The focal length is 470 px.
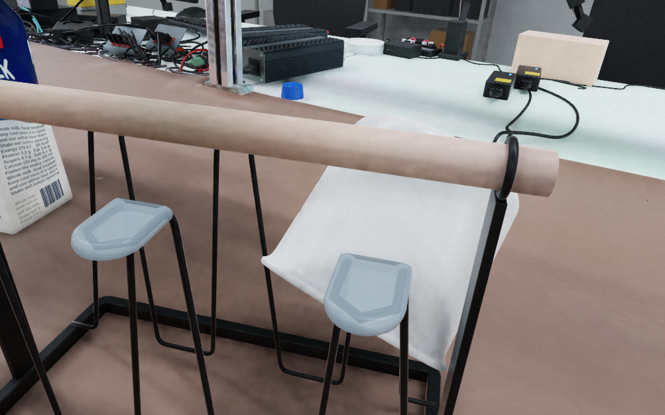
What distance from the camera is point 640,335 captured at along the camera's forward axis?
327 millimetres

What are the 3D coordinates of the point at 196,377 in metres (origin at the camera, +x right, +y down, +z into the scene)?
(-0.080, 0.100, 0.277)

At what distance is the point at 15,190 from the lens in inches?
15.35

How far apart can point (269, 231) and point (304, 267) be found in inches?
9.41

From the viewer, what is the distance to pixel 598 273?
0.390m

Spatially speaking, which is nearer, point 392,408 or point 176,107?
point 176,107

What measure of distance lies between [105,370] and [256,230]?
0.176 meters

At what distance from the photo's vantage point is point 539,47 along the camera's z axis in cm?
105.4

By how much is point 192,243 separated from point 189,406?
16.6cm

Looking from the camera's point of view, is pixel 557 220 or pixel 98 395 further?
pixel 557 220

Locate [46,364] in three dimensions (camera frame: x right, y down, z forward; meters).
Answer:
(-0.166, 0.091, 0.272)

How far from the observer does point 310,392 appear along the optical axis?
272 millimetres

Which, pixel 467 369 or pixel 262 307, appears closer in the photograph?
pixel 467 369

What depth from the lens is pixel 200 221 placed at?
43.2 centimetres

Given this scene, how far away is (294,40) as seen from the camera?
3.342ft

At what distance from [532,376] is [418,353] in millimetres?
151

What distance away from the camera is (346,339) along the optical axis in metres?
0.247
